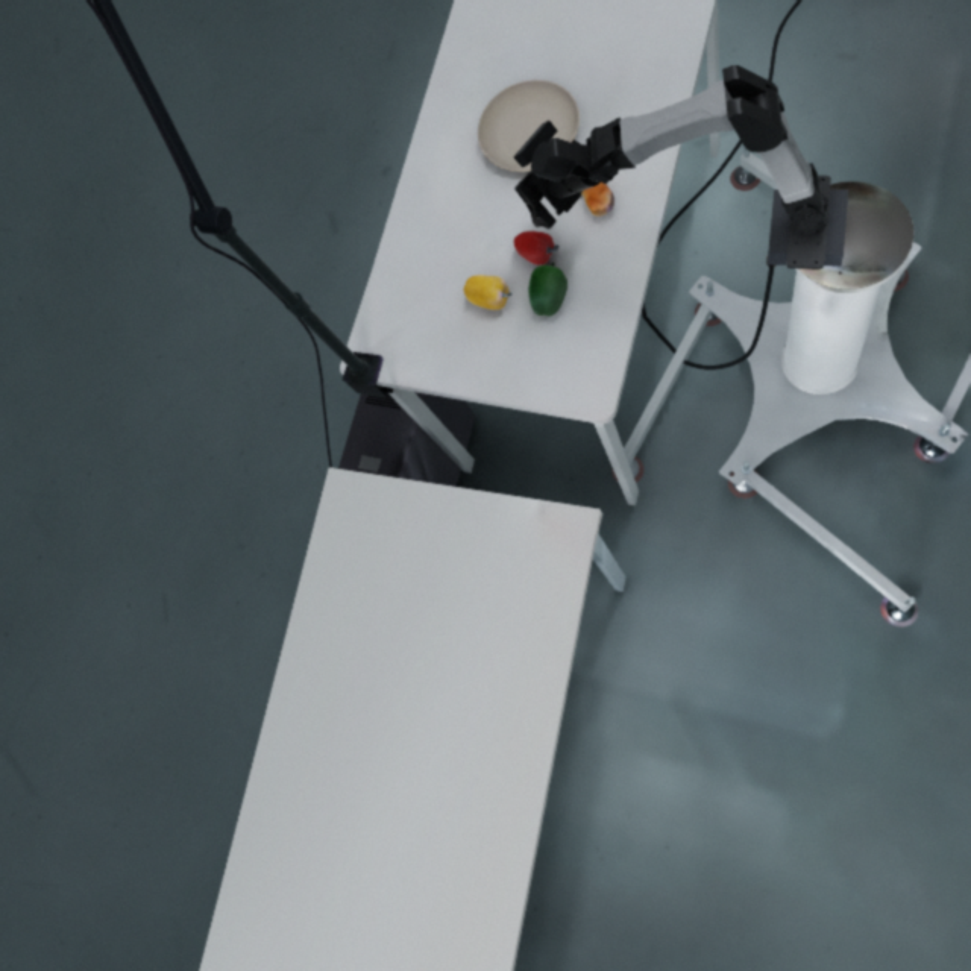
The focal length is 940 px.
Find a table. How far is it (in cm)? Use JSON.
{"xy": [320, 862], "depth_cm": 181.5}
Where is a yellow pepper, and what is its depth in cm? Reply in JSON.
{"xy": [496, 296], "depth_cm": 189.4}
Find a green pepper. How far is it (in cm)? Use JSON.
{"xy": [553, 293], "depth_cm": 187.0}
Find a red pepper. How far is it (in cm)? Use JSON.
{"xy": [542, 243], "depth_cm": 190.6}
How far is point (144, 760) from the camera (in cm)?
277.3
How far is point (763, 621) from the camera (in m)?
2.450
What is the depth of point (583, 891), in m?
2.387
